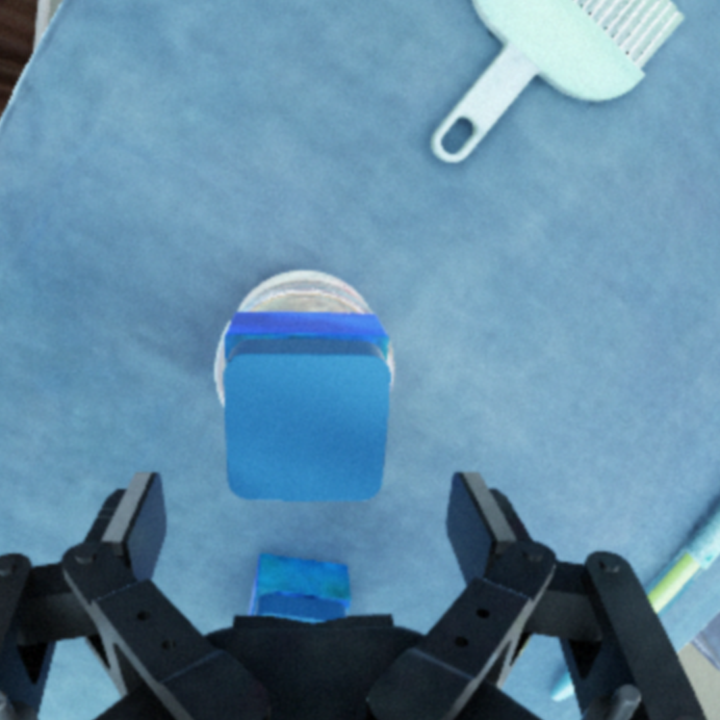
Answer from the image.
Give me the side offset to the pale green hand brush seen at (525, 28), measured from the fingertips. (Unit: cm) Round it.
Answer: 12 cm right
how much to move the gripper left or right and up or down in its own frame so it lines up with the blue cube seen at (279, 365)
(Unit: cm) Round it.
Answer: 1 cm left, 3 cm up
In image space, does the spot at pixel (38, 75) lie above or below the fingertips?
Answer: above
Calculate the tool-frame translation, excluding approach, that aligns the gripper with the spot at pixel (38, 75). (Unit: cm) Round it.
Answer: 15 cm left, 16 cm up
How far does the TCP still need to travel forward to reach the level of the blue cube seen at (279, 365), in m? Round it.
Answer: about 0.04 m
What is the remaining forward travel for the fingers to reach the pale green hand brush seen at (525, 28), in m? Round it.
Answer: about 0.15 m
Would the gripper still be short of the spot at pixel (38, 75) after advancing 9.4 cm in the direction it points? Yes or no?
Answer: yes
